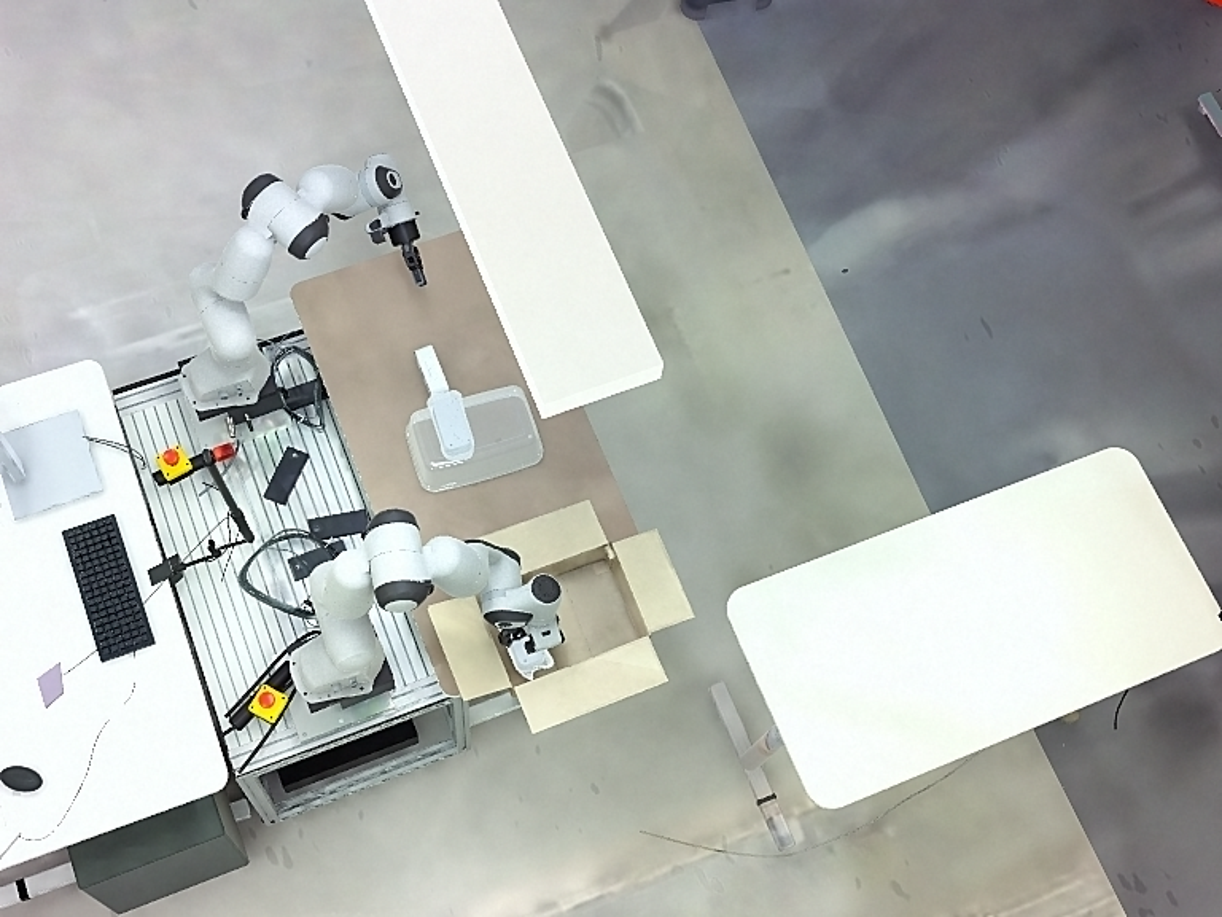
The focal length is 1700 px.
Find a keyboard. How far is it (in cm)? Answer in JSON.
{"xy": [107, 586], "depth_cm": 417.2}
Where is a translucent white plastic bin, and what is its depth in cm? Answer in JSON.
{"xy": [509, 414], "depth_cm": 423.8}
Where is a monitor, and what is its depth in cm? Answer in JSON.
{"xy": [48, 456], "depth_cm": 429.6}
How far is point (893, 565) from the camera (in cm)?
426.8
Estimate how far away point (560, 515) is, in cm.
412.3
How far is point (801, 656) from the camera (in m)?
4.159
